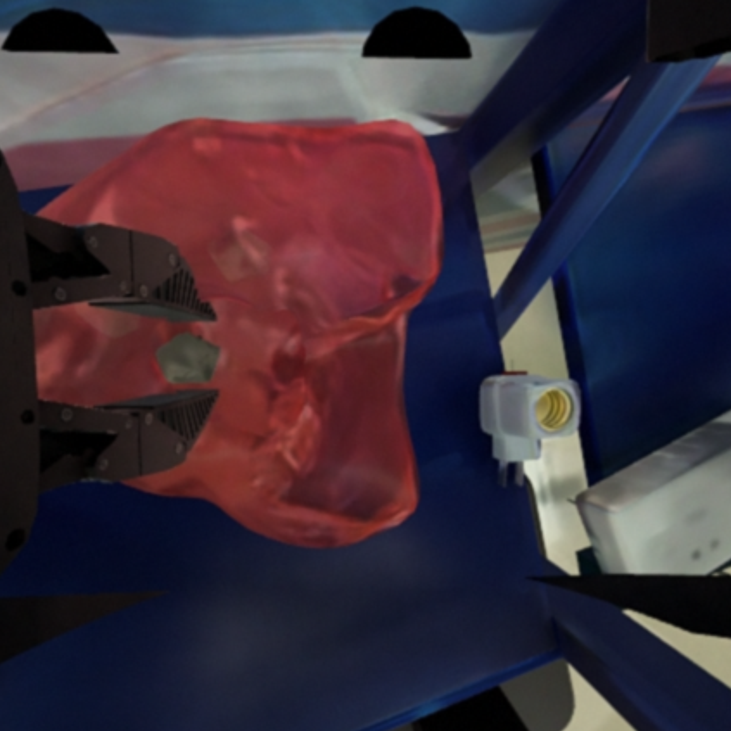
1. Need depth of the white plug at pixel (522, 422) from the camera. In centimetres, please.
It's roughly 21.2 cm from the lens.
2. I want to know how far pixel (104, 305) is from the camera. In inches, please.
Somewhere near 5.0 in.
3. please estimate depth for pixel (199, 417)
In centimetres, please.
16.8 cm, roughly.
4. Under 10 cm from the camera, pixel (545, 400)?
no
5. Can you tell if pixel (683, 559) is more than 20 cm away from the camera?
yes
